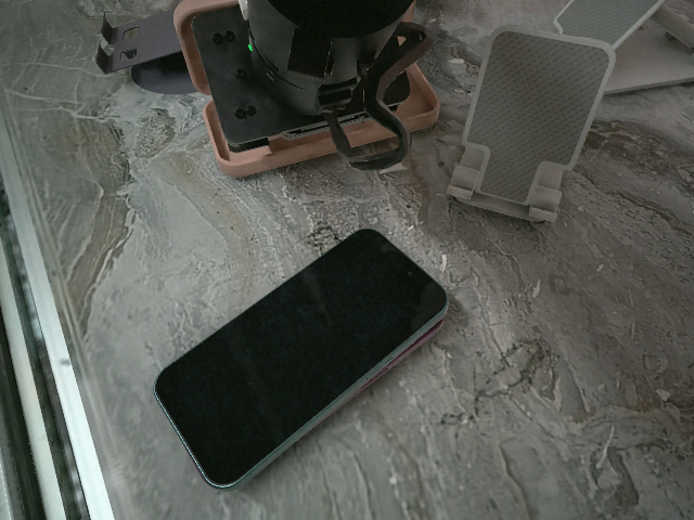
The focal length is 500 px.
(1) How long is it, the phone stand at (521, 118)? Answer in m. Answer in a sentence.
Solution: My estimate is 0.103 m.
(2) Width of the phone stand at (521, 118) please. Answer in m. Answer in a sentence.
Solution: That'd be about 0.065 m.
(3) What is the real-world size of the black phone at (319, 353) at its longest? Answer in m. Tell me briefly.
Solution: Around 0.146 m, longest side.
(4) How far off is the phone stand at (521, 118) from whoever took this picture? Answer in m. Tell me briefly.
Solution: 0.282 m or so.
